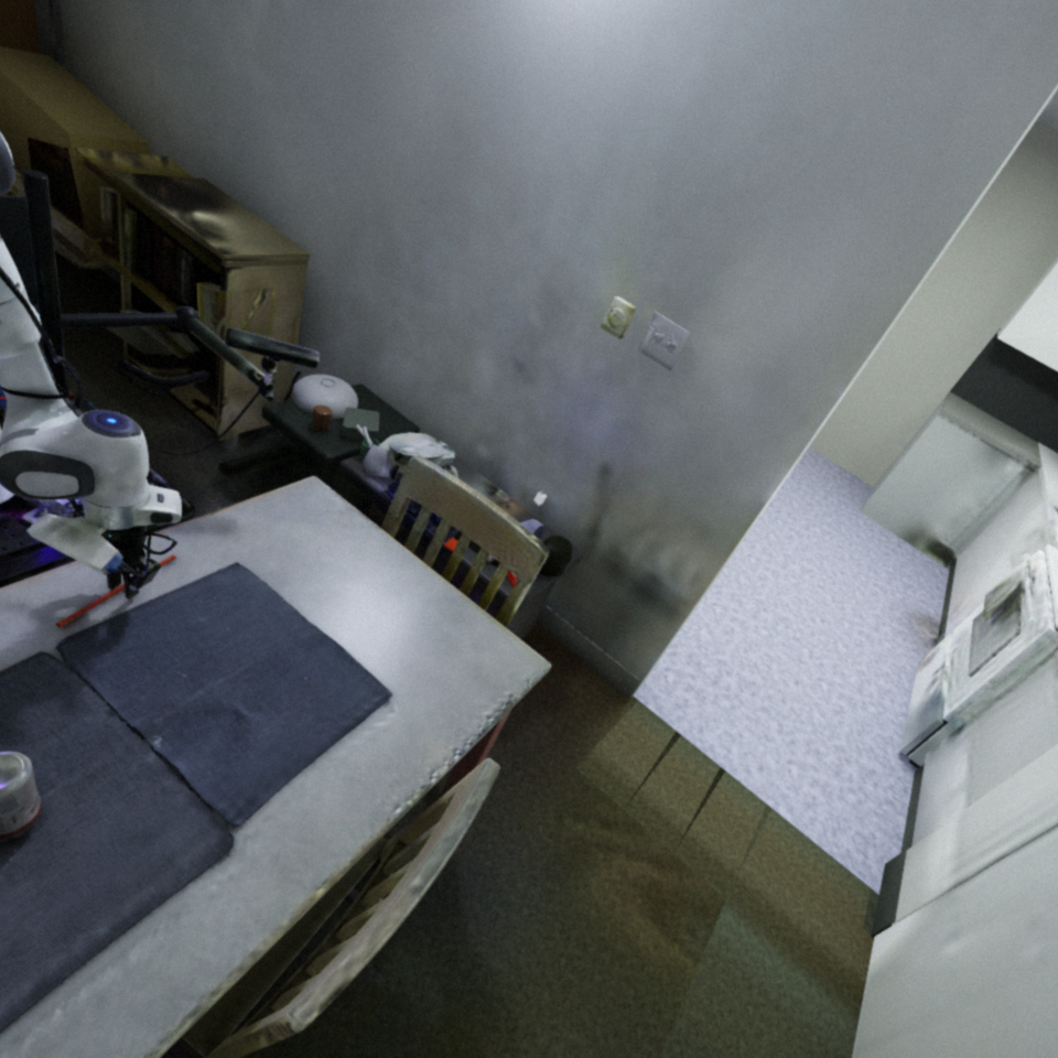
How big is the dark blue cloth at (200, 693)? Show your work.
True span ≈ 33.8 cm
Edge pixels: (150, 745), (289, 604)
Span in pixels = √((289 - 150)² + (745 - 604)²) = 198 px
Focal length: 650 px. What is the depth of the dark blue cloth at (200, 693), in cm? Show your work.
Depth = focal length · true span / span in pixels = 650 · 33.8 / 198 = 111.0 cm
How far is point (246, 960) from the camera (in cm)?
83.9
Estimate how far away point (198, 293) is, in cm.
231.4
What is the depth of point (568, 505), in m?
2.281
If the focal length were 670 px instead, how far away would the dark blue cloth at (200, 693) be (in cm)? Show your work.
Depth = focal length · true span / span in pixels = 670 · 33.8 / 198 = 114.4 cm
